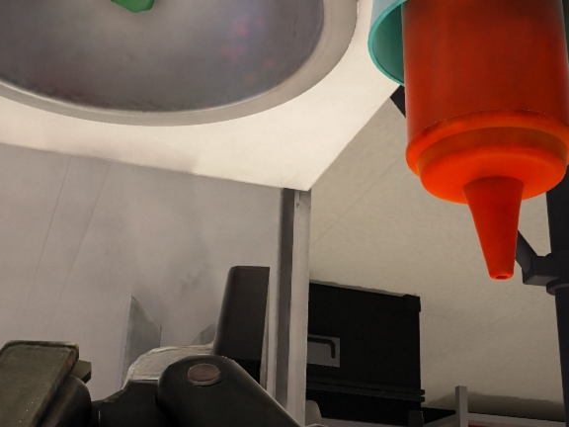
**Question:** At what distance from the camera does the orange bottle at (522, 134) appear?
**Answer:** 17.4 centimetres

**Question:** distance camera point (138, 110)
**Answer:** 37.2 centimetres

**Question:** Point (129, 101) — depth?
**Answer:** 37.3 centimetres

**Question:** Distance, point (193, 377) to the orange bottle at (522, 134)?
**Answer:** 8.9 centimetres

